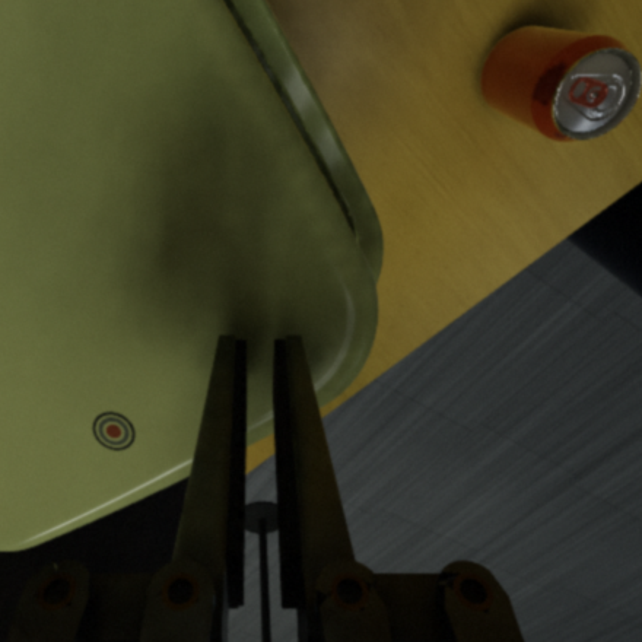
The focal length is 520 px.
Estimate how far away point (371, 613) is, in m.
0.08
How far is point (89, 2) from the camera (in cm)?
12.8
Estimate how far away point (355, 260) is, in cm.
14.2
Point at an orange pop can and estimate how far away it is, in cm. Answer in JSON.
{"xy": [544, 98], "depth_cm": 33.3}
